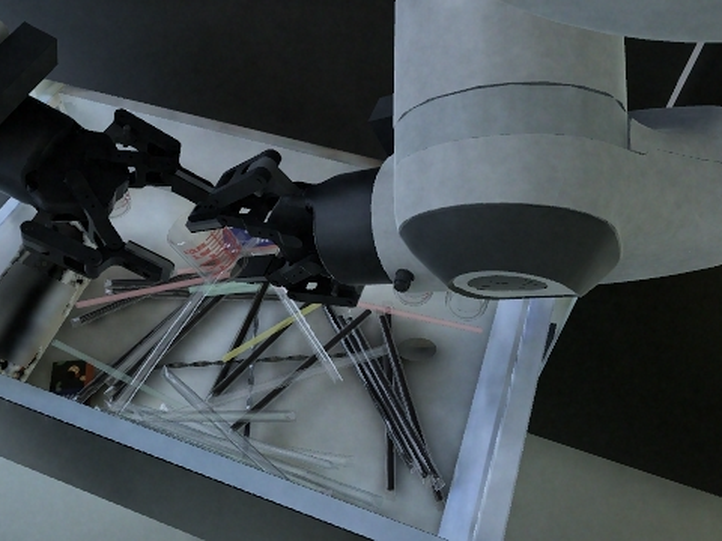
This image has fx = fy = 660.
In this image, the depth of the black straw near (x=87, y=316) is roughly 64.1 cm.
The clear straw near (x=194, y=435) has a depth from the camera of 55.8 cm.
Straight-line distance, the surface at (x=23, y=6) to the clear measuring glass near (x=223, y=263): 31.3 cm.
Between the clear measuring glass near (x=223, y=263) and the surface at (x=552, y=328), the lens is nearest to the clear measuring glass near (x=223, y=263).
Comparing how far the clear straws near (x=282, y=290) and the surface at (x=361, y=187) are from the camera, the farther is the clear straws near (x=282, y=290).
